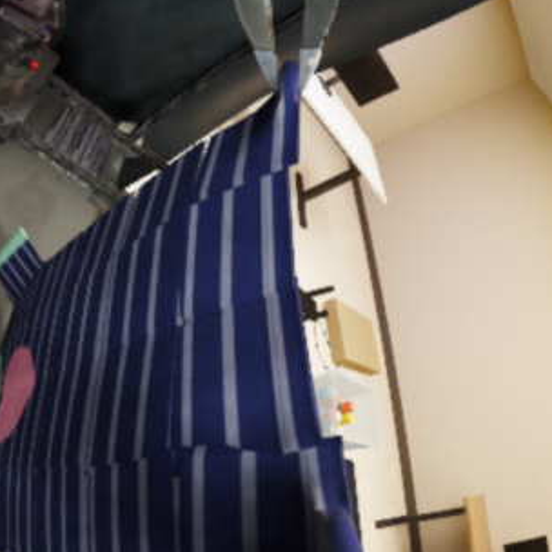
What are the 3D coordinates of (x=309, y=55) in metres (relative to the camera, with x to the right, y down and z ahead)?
(0.019, -0.140, 0.238)

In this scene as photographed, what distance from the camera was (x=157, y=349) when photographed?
0.749 feet

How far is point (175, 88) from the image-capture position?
74.8 cm

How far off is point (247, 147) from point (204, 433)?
177mm

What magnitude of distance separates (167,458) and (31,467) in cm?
17.1

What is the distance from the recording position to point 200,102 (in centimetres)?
78.5

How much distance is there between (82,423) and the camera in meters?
0.241

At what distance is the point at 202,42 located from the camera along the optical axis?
2.183ft

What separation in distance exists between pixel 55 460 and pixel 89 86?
29.09 inches

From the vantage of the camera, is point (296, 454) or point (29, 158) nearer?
point (296, 454)

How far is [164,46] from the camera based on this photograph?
0.665 meters

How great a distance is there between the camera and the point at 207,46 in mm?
674

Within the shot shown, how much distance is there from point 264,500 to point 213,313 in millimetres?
105

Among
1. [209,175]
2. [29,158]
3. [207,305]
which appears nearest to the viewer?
[207,305]

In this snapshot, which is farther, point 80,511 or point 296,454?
point 80,511

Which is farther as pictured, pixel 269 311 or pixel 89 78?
pixel 89 78

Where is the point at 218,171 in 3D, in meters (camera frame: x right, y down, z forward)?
(-0.038, -0.069, 0.267)

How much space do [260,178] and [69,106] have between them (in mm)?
693

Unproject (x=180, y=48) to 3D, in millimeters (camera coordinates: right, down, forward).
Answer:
(-181, -416, 671)

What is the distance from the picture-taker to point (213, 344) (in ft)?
0.682

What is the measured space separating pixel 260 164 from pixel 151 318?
114mm

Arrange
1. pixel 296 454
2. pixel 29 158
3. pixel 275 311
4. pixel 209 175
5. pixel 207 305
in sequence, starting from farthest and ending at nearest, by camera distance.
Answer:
pixel 29 158 > pixel 209 175 > pixel 207 305 > pixel 275 311 > pixel 296 454

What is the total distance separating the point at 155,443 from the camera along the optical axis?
0.192 meters
